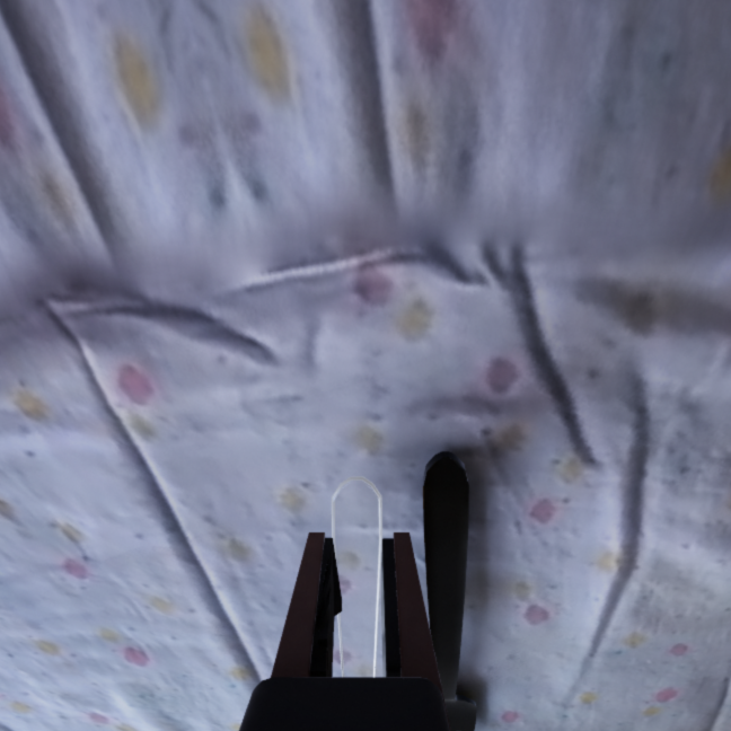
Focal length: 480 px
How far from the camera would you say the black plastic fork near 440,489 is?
13.3 cm
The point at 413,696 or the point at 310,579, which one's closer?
the point at 413,696
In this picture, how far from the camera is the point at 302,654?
9.6 cm
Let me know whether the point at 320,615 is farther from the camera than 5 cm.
yep
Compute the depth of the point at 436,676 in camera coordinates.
9.2 cm
